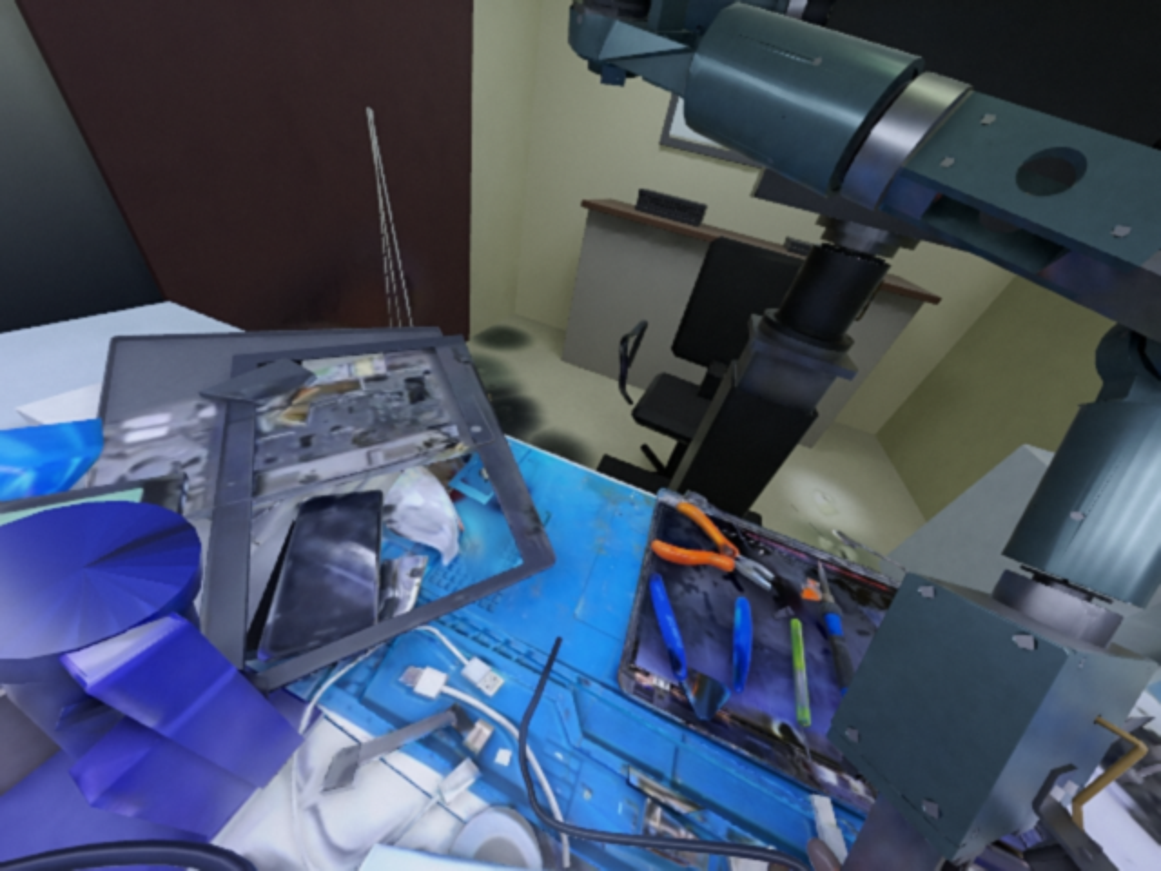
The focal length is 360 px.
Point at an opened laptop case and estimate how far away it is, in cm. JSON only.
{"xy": [323, 416], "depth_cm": 37.3}
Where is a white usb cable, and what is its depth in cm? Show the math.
Location: (419, 681)
Endpoints: (404, 672), (505, 718)
Size in pixels = sqrt((505 - 404)^2 + (718 - 672)^2) = 111 px
Real size: about 7.8 cm
Distance from the camera = focal length * real size / size in pixels = 360 * 7.8 / 111 = 25.3 cm
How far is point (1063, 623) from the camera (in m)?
0.150
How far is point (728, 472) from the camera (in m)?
0.668
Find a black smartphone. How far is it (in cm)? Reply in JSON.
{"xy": [314, 588], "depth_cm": 26.4}
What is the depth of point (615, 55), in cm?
21.9
